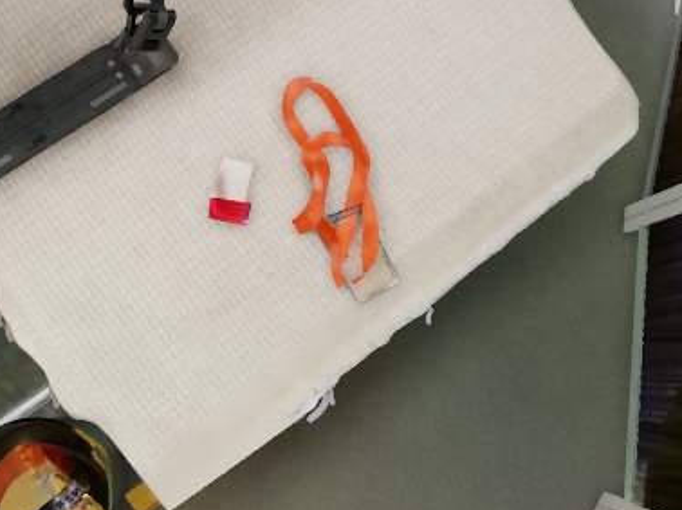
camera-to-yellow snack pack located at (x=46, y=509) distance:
1.56 m
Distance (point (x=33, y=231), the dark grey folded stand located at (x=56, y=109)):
0.13 m
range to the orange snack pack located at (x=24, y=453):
1.60 m
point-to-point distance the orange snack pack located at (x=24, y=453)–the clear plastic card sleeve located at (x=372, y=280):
0.69 m
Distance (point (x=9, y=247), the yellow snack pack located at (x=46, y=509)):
0.56 m
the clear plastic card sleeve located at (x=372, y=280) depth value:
1.19 m
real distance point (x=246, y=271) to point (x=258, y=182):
0.10 m
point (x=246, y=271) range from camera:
1.18 m
